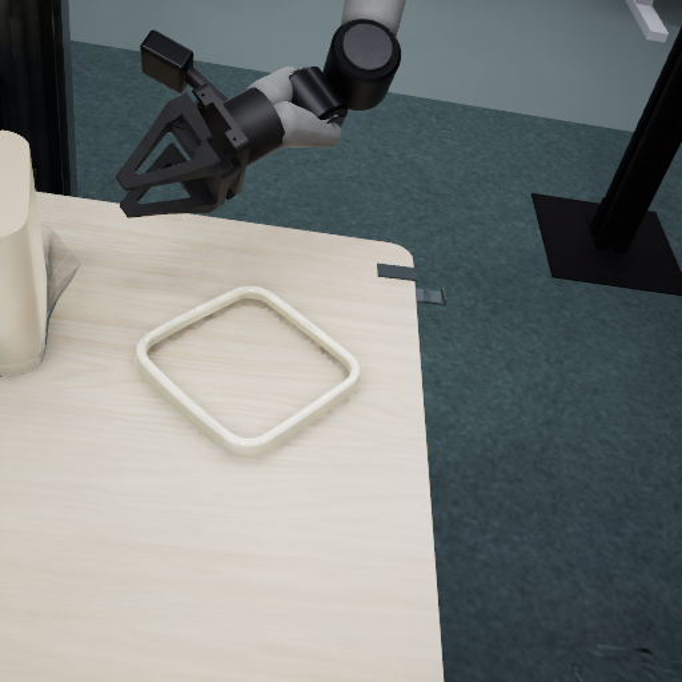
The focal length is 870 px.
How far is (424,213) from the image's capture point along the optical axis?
211.5 cm

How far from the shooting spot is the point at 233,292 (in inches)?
32.94

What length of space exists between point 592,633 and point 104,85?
5.839 ft

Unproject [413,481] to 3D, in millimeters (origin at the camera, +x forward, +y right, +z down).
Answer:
(730, 61, 118)

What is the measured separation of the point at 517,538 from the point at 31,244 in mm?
1033

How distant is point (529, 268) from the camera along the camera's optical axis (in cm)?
202.6

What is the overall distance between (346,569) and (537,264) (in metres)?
1.499

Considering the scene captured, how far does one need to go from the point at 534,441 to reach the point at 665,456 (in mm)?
259

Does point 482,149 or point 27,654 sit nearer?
point 27,654

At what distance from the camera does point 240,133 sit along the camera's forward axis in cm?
70.1

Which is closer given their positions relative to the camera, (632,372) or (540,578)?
(540,578)

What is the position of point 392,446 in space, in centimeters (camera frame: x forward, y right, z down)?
(75.4, 4.4, 9.1)

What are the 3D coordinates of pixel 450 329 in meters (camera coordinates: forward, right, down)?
(1.823, 0.230, -0.024)

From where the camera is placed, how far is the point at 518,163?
7.762 feet

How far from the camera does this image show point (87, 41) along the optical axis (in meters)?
2.457

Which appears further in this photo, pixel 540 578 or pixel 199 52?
pixel 199 52

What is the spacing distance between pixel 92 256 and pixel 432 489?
2.737 ft

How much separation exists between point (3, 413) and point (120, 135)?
156.0 cm

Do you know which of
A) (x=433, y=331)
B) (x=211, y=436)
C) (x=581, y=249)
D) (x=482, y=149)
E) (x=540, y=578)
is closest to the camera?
(x=211, y=436)

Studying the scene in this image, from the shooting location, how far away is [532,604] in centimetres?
138.0

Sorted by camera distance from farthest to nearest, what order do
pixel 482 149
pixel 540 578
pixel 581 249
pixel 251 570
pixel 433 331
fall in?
pixel 482 149, pixel 581 249, pixel 433 331, pixel 540 578, pixel 251 570

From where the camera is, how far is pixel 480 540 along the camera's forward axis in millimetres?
1452

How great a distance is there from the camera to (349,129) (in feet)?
7.686
